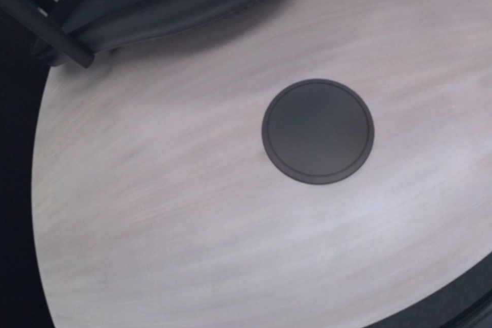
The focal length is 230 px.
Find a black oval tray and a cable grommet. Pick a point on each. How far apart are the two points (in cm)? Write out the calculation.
Black oval tray: at (153, 6), depth ≈ 8.0 cm
Cable grommet: at (321, 139), depth ≈ 9.4 cm
Gap across the image ≈ 9.9 cm
Depth gap = 9.4 - 8.0 = 1.4 cm
Distance = √(gap across the image² + depth gap²) = √(9.9² + 1.4²) = 10.0 cm
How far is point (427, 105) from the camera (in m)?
0.092
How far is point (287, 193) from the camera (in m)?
0.093
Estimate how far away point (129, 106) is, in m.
0.122
